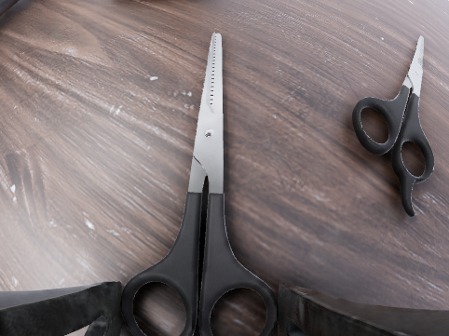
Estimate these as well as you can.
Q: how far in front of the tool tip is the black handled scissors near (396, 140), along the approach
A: ~0.028 metres
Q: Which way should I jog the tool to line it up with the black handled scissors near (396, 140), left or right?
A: Right
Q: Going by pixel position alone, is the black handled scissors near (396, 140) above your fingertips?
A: Yes
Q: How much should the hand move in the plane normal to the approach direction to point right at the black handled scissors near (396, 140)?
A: Right 0.095 metres / up 0.058 metres
